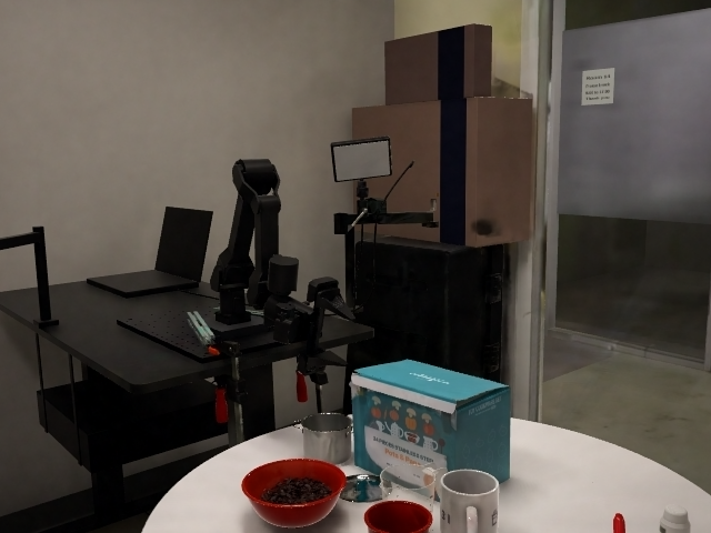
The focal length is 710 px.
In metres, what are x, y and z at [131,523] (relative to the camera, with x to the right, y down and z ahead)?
(-0.792, 0.910, 2.501)

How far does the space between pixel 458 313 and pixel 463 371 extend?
23.6 cm

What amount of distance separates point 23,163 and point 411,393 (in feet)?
5.584

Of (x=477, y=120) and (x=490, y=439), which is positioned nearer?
(x=490, y=439)

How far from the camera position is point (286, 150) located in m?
2.940

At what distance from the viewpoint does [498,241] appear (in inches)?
104.70

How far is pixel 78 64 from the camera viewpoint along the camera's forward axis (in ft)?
7.733

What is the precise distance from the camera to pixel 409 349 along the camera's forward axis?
2.760 meters

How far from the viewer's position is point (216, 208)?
2758 millimetres

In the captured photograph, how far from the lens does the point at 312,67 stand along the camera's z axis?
9.773 feet

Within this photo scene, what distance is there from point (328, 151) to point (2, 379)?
1559 mm

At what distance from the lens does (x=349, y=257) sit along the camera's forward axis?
6.055ft

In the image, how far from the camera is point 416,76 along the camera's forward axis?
273.0cm

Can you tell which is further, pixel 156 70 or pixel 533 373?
pixel 533 373

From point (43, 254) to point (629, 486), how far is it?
1.404 metres

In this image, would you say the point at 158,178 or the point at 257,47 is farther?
the point at 257,47

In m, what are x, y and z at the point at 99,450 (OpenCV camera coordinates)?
(-0.667, 0.479, 1.841)
